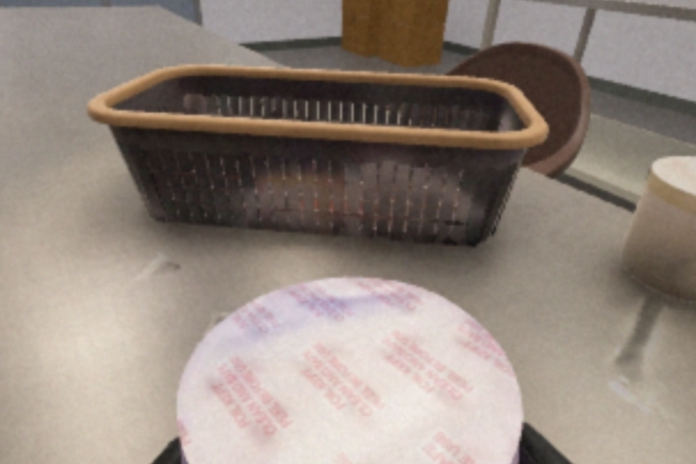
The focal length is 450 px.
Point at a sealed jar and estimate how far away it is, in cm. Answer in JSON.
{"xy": [311, 389], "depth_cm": 8.0}
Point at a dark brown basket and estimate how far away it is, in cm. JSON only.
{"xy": [168, 138], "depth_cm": 26.2}
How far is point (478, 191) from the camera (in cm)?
26.0
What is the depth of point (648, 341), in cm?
21.8
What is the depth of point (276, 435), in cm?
7.2
